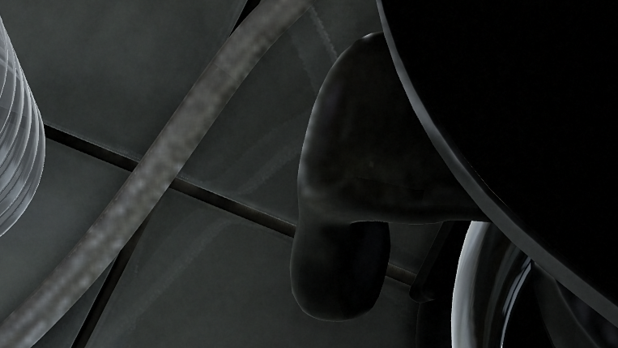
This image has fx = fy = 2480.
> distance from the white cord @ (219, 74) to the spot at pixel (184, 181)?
Roughly 4.3 centimetres in a straight line.
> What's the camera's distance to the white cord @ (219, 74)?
62.1 centimetres from the camera.
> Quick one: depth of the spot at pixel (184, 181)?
Maybe 65.3 centimetres.
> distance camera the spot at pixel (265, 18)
Maybe 62.0 centimetres.
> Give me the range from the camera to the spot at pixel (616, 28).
The depth is 37.6 centimetres.
